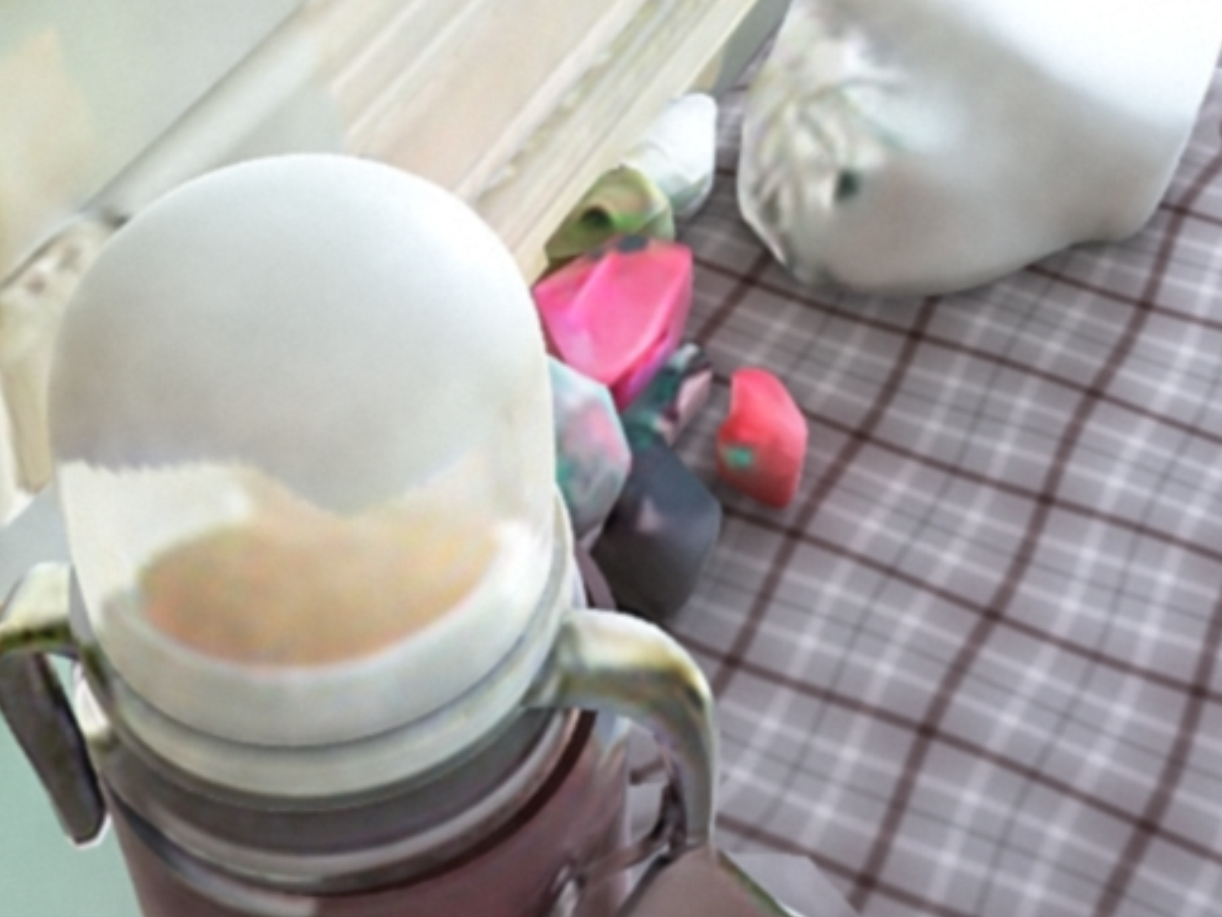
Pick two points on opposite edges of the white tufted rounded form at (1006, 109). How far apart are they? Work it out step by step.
True size ~ 18.2 cm
Endpoints: (780, 28), (1173, 170)
Apparent size = sqrt((1173 - 780)**2 + (170 - 28)**2) = 418 px
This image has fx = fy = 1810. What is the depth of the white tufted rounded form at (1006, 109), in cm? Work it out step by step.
Distance from the camera = focal length * true size / apparent size = 1810 * 18.2 / 418 = 78.8 cm
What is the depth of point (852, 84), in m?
0.758
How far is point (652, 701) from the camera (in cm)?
25.1
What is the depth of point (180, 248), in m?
0.219
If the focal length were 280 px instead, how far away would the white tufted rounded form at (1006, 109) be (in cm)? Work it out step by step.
Distance from the camera = focal length * true size / apparent size = 280 * 18.2 / 418 = 12.2 cm
